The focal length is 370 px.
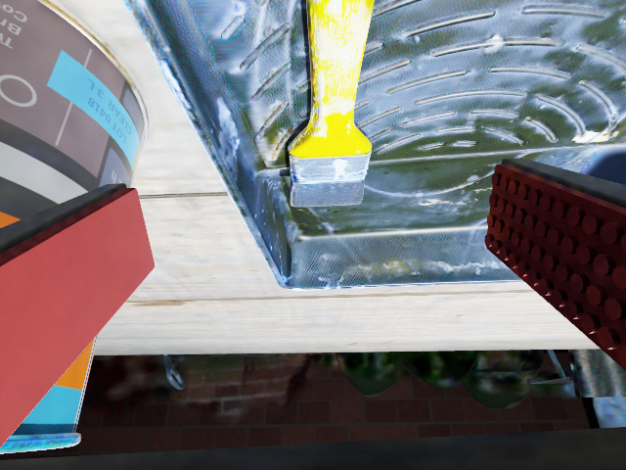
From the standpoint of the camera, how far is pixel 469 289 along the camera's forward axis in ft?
1.745

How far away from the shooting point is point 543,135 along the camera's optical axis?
206 millimetres

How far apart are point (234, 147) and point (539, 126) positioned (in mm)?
160

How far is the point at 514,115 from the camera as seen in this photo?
0.612 feet

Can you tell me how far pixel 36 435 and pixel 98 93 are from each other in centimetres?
14.0

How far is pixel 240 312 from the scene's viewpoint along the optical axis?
623mm

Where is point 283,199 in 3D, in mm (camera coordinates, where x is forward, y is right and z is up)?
(301, -24, 29)

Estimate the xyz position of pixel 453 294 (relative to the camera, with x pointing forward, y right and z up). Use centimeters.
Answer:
(55.1, 20.6, -8.7)

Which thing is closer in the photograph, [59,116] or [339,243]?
[59,116]

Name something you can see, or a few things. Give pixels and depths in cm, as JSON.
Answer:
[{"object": "yellow handled paintbrush", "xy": [322, 167], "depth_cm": 20.7}]

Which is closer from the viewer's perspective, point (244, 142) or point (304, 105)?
point (304, 105)

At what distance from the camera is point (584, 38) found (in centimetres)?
14.7

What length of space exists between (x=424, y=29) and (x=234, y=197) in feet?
0.416

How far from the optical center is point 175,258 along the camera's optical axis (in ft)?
1.367

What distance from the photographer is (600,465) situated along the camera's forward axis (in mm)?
19

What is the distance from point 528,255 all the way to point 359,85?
11.6cm

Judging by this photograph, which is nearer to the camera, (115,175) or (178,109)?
(115,175)

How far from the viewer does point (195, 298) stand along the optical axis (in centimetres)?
54.6
